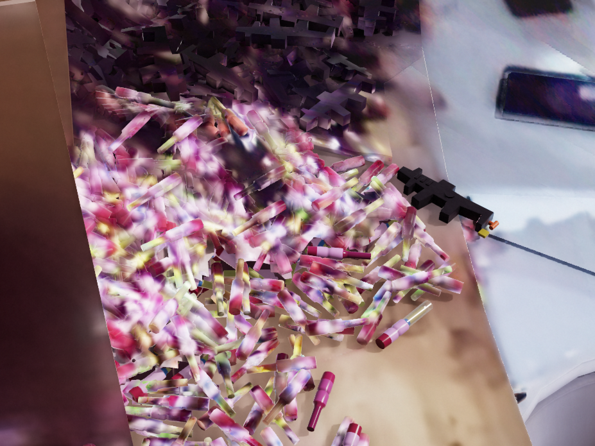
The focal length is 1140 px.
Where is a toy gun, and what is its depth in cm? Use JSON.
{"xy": [447, 197], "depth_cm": 106.9}
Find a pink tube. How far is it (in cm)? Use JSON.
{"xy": [291, 309], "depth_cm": 94.7}
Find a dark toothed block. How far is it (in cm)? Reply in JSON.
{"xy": [334, 104], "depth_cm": 114.4}
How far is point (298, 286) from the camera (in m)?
0.995
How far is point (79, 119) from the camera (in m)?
1.016
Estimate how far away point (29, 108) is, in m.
0.630
